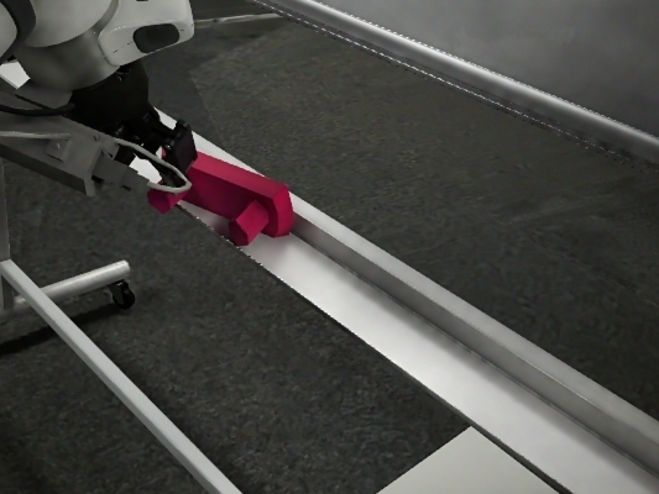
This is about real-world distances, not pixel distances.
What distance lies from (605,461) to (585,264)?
1697 mm

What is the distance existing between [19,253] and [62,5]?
1.42 m

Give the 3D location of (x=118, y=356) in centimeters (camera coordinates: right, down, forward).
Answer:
(-43.2, 22.4, 151.8)

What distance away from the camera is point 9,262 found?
1.38 metres

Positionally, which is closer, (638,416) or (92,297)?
(638,416)

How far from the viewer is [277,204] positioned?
0.70 metres

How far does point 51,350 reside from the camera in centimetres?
150.2

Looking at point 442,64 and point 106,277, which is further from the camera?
point 106,277

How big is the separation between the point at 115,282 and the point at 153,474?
0.49 m

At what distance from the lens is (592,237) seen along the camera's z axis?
230.0 cm

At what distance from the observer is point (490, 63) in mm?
533

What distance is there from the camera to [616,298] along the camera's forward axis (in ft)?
6.63

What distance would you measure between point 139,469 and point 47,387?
0.27m

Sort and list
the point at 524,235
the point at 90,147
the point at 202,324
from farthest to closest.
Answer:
the point at 524,235, the point at 202,324, the point at 90,147

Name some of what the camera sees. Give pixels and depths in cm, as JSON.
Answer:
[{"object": "magenta holder", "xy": [246, 189], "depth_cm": 70.1}]

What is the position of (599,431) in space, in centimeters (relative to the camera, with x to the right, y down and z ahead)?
(20.0, 13.7, 55.9)

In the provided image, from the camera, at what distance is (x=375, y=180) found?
7.867ft

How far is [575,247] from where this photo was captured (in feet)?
7.31
